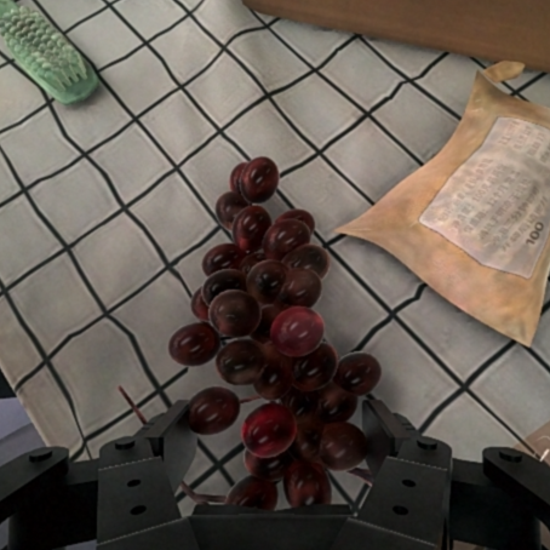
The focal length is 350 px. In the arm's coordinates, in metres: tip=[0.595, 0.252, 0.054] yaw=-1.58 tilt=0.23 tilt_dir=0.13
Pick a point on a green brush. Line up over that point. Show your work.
Green brush: at (64, 74)
Spot straight below the gripper: (283, 415)
Gap right in the picture: about -0.131 m
Gap up in the picture: about 0.192 m
Picture right, in the arm's axes = (cos(yaw), sin(yaw)) = (cos(-1.58), sin(-1.58)) = (-0.009, -1.000)
Picture up, in the arm's axes = (-sin(yaw), cos(yaw)) = (1.000, -0.009)
Move = gap right * picture right + gap up * picture up = -0.131 * (-0.009, -1.000) + 0.192 * (1.000, -0.009) = (0.193, 0.129) m
Target = tip + move = (0.595, 0.252) + (0.193, 0.129) = (0.788, 0.381) m
Distance to move = sqrt(0.193^2 + 0.129^2) = 0.232 m
Lined up before moving (within 0.02 m)? 0.232 >= 0.02, so no
